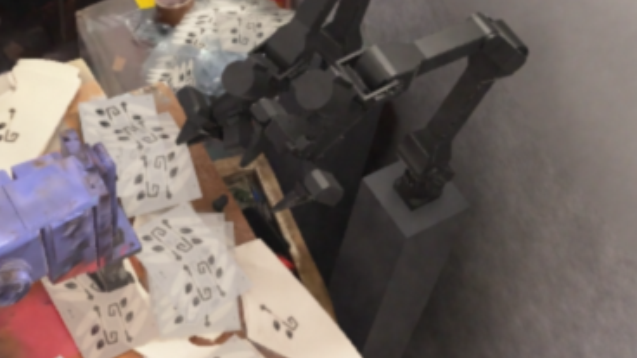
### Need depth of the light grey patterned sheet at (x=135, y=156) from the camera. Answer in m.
Somewhere near 2.03 m.

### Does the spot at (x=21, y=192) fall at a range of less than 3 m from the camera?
Yes.

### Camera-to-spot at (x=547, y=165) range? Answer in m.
Approximately 2.00 m.

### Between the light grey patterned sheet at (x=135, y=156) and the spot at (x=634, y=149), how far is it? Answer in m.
My estimate is 0.82 m.

